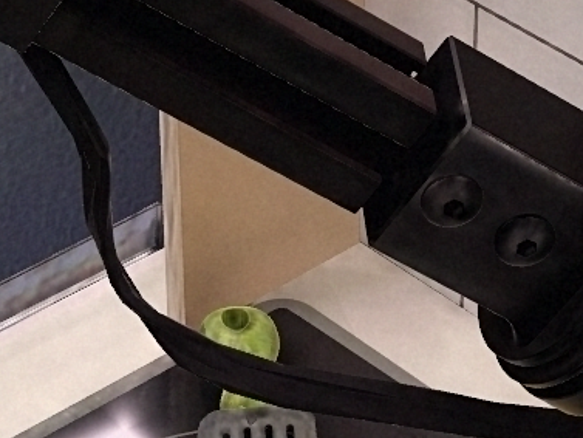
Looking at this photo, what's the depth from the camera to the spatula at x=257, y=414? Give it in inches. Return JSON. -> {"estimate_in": 29.8}
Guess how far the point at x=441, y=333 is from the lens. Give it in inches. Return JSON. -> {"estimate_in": 32.5}
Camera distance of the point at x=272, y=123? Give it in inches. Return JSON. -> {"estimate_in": 14.4}
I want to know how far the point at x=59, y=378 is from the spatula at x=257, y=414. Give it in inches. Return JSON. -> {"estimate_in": 3.1}
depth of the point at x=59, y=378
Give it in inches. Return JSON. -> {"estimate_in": 31.8}
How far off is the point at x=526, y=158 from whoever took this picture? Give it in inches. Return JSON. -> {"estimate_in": 14.5}
